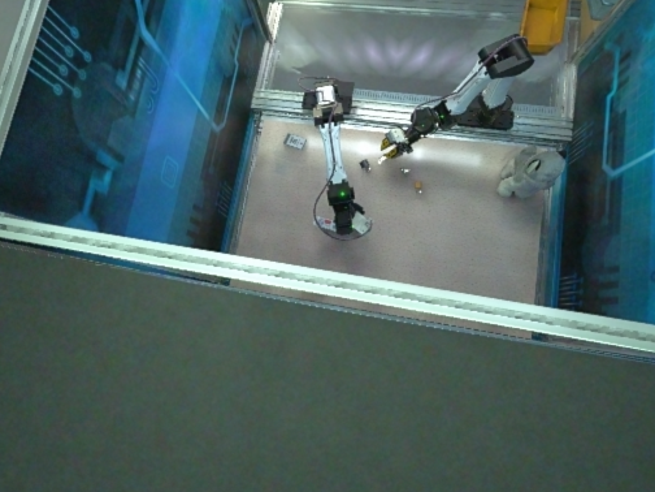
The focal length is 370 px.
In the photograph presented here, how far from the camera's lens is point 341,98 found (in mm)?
1506

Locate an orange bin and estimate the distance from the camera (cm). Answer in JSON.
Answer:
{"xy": [537, 20], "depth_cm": 152.3}

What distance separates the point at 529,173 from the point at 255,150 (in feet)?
3.392

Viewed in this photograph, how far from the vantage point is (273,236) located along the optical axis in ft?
4.755

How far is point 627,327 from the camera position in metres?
0.438

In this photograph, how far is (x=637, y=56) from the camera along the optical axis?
1.132m

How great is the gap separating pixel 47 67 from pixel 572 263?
1.495m

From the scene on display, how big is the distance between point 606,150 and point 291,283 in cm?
121.1

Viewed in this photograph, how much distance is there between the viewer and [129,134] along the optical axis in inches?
32.44

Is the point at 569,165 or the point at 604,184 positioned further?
the point at 569,165

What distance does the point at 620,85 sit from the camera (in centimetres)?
118.9

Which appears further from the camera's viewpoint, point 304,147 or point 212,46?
point 304,147

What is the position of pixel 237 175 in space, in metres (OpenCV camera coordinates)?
(-0.378, -0.292, 1.521)

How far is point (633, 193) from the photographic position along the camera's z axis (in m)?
1.049

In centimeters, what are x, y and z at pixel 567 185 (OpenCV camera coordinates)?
(86.3, -21.9, 140.5)

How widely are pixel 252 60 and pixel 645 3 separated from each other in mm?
1280

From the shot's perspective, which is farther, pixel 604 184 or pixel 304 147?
pixel 304 147

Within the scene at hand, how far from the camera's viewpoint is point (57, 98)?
24.64 inches
